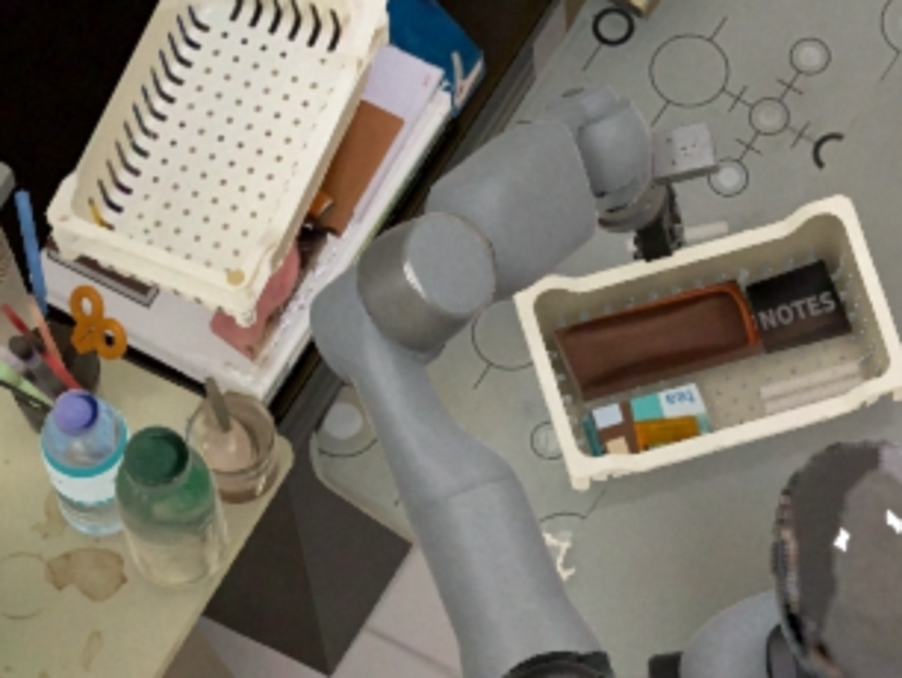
Please check if the brown rectangular container near (697,337)'s width goes beyond 0.5 feet.
Options: No | Yes
No

